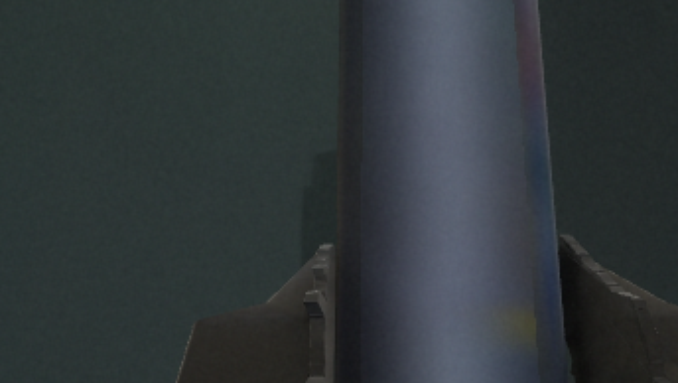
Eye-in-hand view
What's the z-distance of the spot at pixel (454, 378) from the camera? 0.116 m from the camera.
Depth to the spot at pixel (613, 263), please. Around 0.186 m.
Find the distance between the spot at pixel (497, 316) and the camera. Somewhere near 0.119 m.
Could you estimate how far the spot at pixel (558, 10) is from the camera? Estimated at 0.226 m.
